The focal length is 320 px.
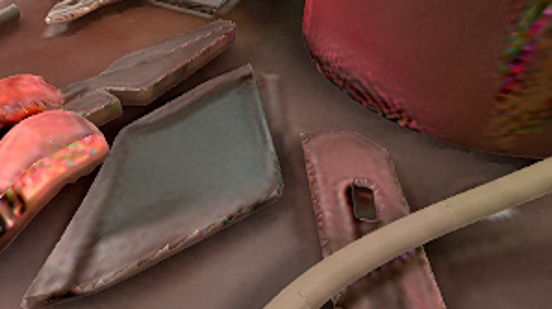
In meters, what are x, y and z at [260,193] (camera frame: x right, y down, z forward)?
(-0.005, 0.010, 0.084)

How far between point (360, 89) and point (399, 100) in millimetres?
13

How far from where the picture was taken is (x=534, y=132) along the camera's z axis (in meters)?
0.104

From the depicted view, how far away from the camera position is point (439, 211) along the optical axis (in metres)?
0.083

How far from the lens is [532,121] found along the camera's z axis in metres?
0.101

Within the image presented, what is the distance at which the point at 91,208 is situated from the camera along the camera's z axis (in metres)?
0.072

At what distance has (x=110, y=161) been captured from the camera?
0.081m

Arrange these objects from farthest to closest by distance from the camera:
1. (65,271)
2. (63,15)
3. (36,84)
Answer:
(63,15) > (36,84) > (65,271)

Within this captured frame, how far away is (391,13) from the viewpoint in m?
0.094

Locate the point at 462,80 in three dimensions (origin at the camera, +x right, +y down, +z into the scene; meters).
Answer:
(0.046, -0.020, 0.096)

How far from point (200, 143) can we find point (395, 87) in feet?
0.201

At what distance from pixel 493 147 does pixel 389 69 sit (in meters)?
0.038

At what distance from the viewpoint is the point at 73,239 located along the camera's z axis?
66 millimetres

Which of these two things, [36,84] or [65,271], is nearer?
[65,271]

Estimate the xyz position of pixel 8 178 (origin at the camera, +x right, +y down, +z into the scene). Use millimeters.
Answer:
(-64, 6, 65)

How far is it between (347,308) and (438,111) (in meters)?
0.064

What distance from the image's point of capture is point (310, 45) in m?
0.133

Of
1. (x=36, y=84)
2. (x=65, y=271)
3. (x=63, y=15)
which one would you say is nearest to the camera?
(x=65, y=271)

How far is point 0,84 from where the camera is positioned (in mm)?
77

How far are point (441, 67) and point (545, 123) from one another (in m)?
0.030

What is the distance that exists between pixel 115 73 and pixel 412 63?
9.0cm
